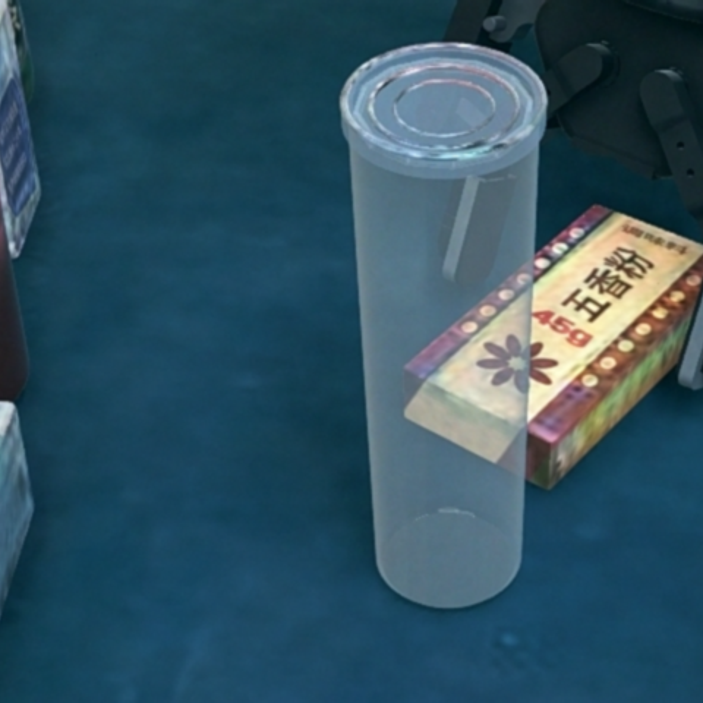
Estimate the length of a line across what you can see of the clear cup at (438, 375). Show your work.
Real span ≈ 4.5 cm
Endpoints: (365, 375), (528, 375)
Apparent span = 528 - 365 = 163 px
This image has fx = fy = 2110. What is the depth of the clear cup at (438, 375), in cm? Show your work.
Distance from the camera = focal length · real span / apparent span = 2110 · 4.5 / 163 = 58.3 cm
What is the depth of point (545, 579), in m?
0.64
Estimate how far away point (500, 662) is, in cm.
61.0
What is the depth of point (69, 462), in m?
0.67
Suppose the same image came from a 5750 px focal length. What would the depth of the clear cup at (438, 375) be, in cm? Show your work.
Distance from the camera = focal length · real span / apparent span = 5750 · 4.5 / 163 = 158.7 cm
